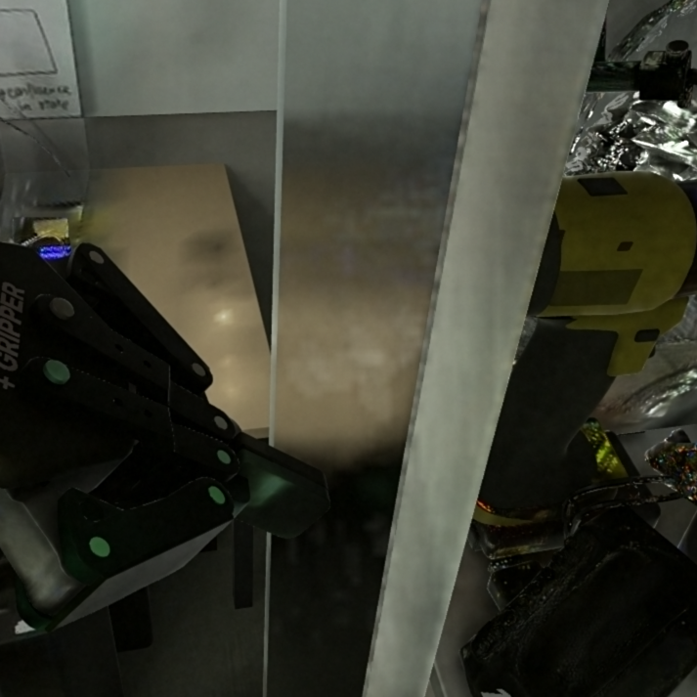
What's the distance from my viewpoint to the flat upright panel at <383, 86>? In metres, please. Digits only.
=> 0.185
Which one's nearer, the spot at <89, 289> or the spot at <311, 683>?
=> spot at <89, 289>
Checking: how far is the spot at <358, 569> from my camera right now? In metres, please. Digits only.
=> 0.228
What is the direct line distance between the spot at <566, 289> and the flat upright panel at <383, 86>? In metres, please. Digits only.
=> 0.231
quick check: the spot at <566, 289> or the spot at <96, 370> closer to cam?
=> spot at <96, 370>
